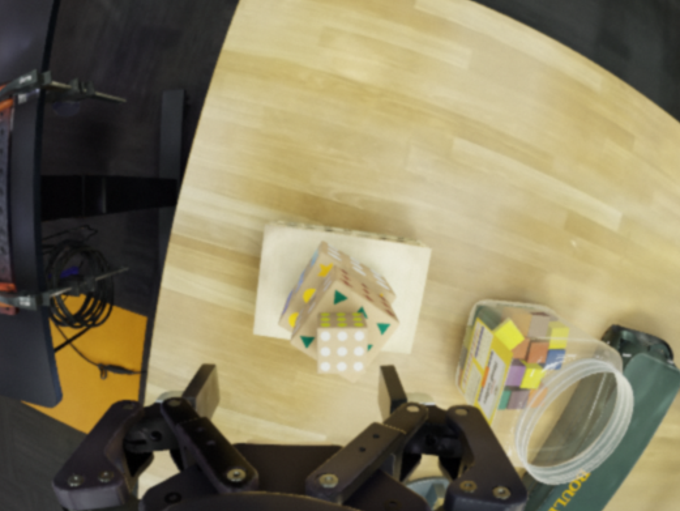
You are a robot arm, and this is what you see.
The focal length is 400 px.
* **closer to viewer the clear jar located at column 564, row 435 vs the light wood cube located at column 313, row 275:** the light wood cube
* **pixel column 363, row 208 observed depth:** 42.6 cm
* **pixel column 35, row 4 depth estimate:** 33.5 cm
